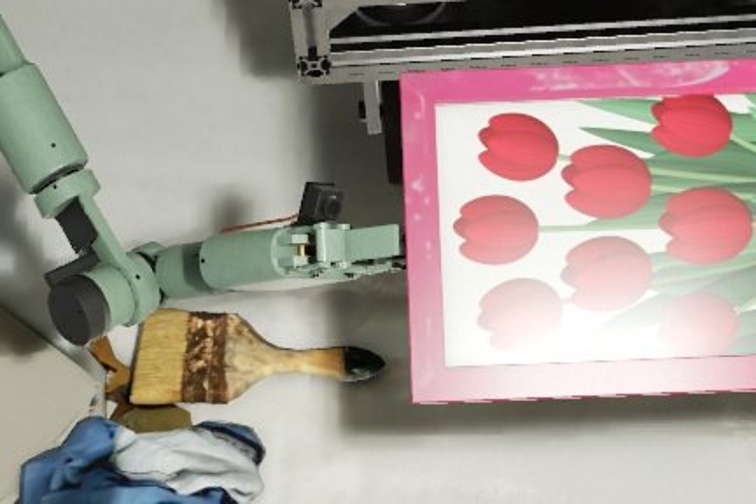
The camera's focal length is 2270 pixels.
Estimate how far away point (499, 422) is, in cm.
206.4
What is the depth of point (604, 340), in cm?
166.1
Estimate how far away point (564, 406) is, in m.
2.073
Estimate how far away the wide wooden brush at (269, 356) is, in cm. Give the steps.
Real size ≈ 22.4 cm
Opposite edges: (136, 356), (379, 356)
Size in the image = 379 - 136 = 243 px
Depth = focal length * real size / size in the image = 2270 * 22.4 / 243 = 209.3 cm
